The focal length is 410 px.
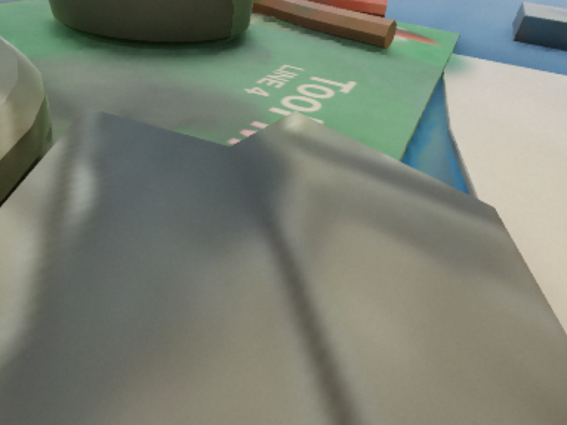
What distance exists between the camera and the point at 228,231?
0.177 ft

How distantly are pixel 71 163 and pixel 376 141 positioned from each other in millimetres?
74

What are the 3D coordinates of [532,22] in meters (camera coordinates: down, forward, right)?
(-0.107, 0.240, 0.140)

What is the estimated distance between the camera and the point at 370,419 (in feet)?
0.123

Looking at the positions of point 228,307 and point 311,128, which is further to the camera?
point 311,128

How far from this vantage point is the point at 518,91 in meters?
0.163

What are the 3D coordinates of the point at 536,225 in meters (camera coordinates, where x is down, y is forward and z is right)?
(0.003, 0.088, 0.052)

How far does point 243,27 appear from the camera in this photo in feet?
0.536

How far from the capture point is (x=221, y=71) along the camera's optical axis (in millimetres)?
137

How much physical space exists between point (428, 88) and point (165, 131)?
0.356 ft

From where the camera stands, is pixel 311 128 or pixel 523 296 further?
pixel 311 128

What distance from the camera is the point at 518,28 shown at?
0.799ft

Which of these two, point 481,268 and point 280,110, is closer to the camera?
point 481,268

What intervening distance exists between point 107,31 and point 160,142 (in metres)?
0.095

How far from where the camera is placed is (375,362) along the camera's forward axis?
4.2 centimetres

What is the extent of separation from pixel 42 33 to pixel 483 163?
158mm

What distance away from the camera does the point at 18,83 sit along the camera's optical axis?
82 mm
